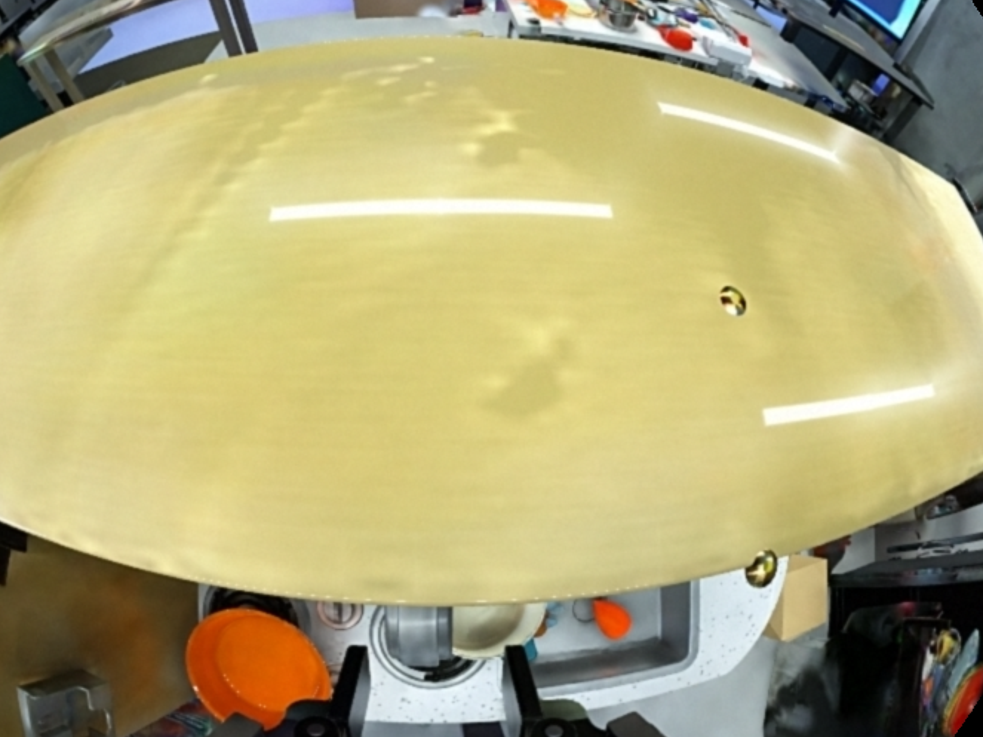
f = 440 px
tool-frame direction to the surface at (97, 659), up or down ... down
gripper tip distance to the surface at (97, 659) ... 0.340 m
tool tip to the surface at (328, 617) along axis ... 0.280 m
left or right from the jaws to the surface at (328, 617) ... left
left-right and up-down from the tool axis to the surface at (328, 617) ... left by 0.120 m, then down by 0.181 m
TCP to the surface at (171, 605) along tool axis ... 0.231 m
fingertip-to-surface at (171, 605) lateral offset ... left by 0.289 m
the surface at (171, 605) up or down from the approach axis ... down
